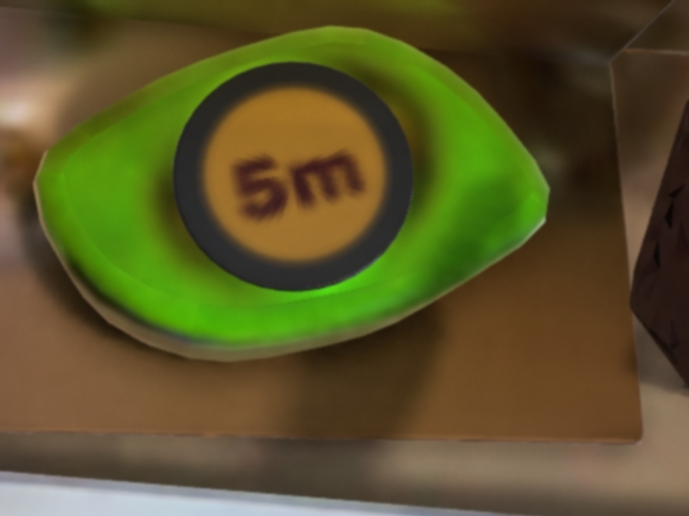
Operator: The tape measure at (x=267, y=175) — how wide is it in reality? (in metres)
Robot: 0.047 metres
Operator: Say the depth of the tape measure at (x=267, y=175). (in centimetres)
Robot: 10.8 centimetres
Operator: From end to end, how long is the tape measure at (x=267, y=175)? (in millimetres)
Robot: 67 millimetres
